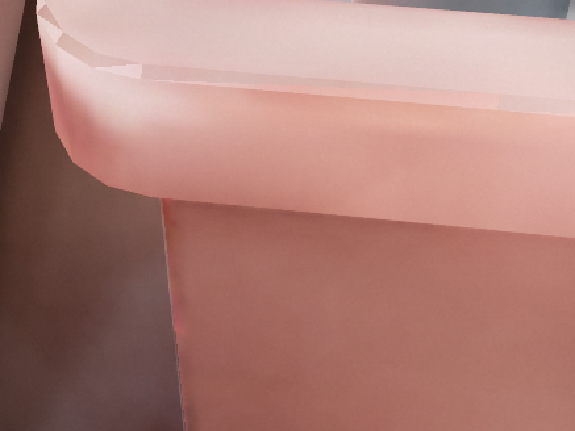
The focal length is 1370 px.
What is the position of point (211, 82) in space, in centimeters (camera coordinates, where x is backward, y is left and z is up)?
(-12.0, 0.7, 1.2)

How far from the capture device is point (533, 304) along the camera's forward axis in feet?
0.510

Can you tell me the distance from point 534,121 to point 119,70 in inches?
1.44

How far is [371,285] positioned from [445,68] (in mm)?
42

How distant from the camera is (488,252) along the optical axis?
150mm

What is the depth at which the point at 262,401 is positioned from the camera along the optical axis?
0.178m

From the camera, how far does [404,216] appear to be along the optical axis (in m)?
0.131

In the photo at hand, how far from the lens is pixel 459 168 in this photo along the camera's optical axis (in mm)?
125

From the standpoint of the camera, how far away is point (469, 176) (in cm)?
12.5

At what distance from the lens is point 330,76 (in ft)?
0.392

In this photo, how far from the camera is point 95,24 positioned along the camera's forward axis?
0.406 feet

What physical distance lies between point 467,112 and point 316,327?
5.2 centimetres

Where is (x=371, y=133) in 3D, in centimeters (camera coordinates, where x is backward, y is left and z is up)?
(-12.3, -0.8, 0.7)

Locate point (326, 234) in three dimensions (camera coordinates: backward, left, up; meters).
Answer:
(-0.150, -0.004, -0.002)

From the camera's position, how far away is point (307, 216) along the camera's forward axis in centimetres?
14.8

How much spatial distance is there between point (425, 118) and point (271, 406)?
0.226 ft
